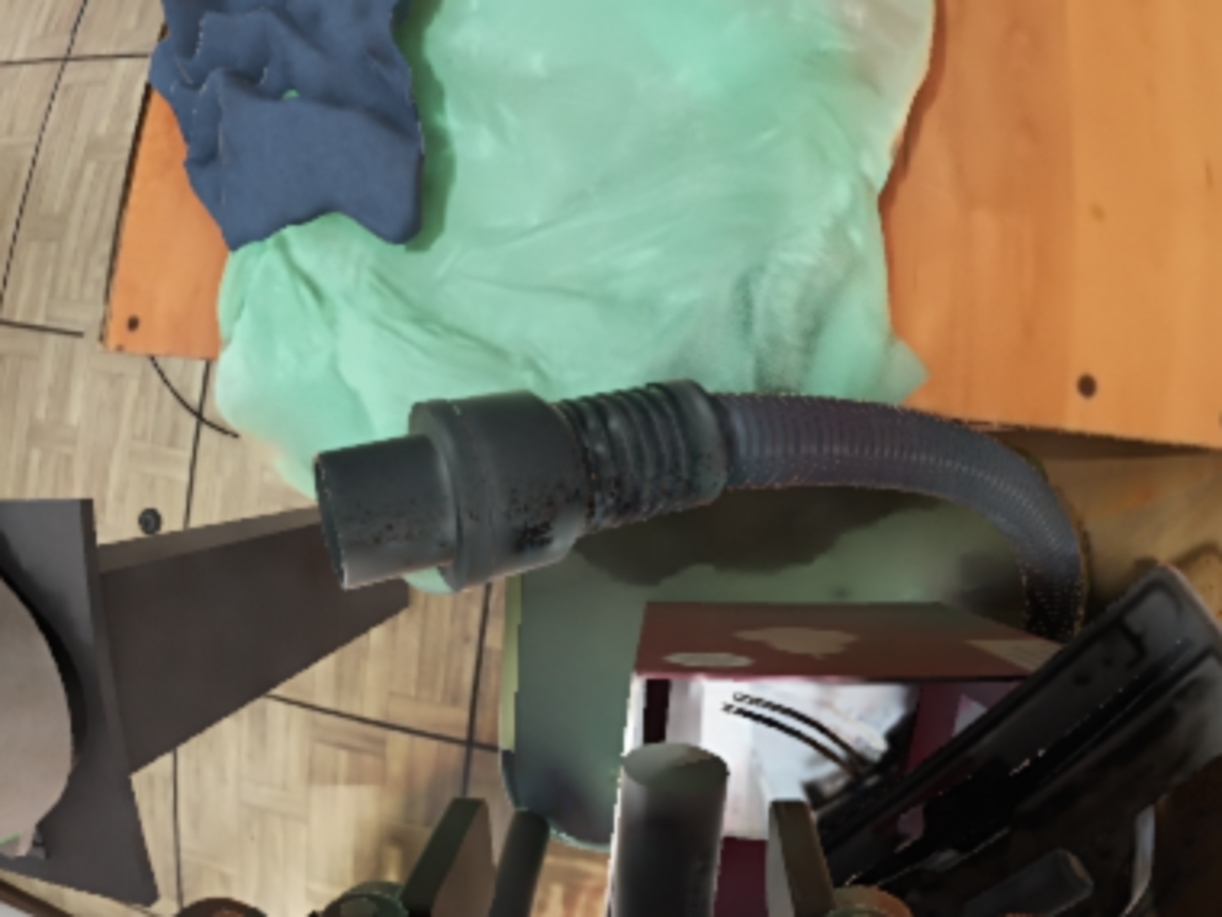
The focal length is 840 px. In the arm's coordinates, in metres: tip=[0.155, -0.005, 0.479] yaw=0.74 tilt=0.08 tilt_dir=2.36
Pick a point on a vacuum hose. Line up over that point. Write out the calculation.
Vacuum hose: at (545, 461)
Spot straight below the gripper: (671, 551)
Offset right in the picture ≈ -0.029 m
Offset up in the picture ≈ 0.067 m
Picture right, in the arm's axes = (cos(yaw), sin(yaw)) = (cos(0.74), sin(0.74)) = (0.738, 0.674)
Picture up, in the arm's axes = (-sin(yaw), cos(yaw)) = (-0.674, 0.738)
Move = offset right · picture right + offset up · picture up = -0.029 · (0.738, 0.674) + 0.067 · (-0.674, 0.738) = (-0.067, 0.030) m
Goal = tip + move = (0.155, -0.005) + (-0.067, 0.030) = (0.088, 0.025) m
Length of the move = √((-0.067)² + 0.030²) = 0.073 m
Already lined up (within 0.02 m)? 0.073 ≥ 0.02, so no
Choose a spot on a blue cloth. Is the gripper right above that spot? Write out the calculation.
Blue cloth: at (213, 59)
Spot straight below the gripper: (671, 551)
Offset right in the picture ≈ -0.206 m
Offset up in the picture ≈ 0.246 m
Picture right, in the arm's axes = (cos(yaw), sin(yaw)) = (cos(0.74), sin(0.74)) = (0.738, 0.674)
Picture up, in the arm's axes = (-sin(yaw), cos(yaw)) = (-0.674, 0.738)
Move = offset right · picture right + offset up · picture up = -0.206 · (0.738, 0.674) + 0.246 · (-0.674, 0.738) = (-0.318, 0.043) m
Goal = tip + move = (0.155, -0.005) + (-0.318, 0.043) = (-0.163, 0.038) m
Length of the move = √((-0.318)² + 0.043²) = 0.321 m
Lined up (within 0.02 m)? 0.321 ≥ 0.02, so no
